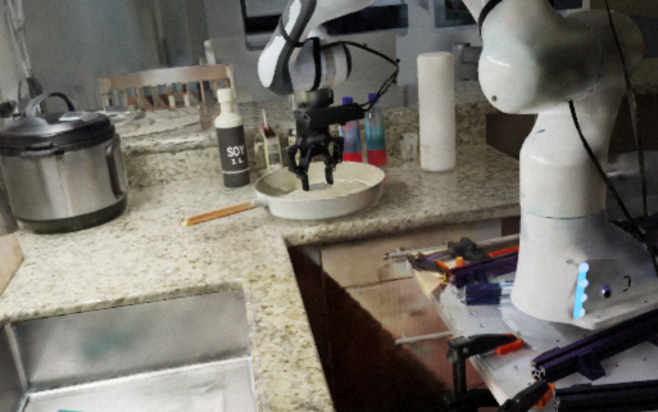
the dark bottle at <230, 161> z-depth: 1.7 meters
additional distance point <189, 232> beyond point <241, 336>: 0.2 meters
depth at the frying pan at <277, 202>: 1.5 meters
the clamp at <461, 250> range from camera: 1.3 meters
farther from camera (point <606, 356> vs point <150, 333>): Point <150, 333>
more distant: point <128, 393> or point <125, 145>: Point <125, 145>
